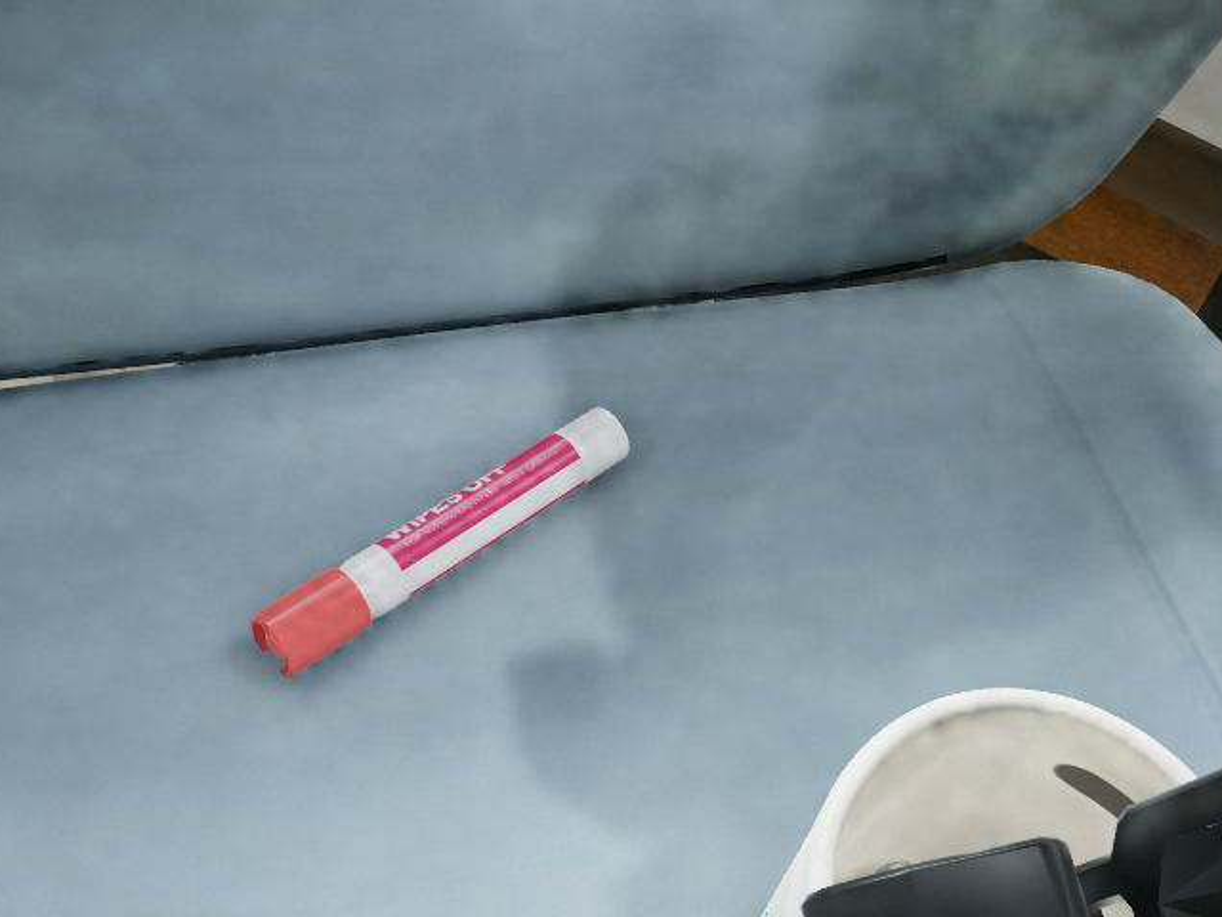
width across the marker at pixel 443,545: 17 mm.
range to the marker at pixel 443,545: 412 mm.
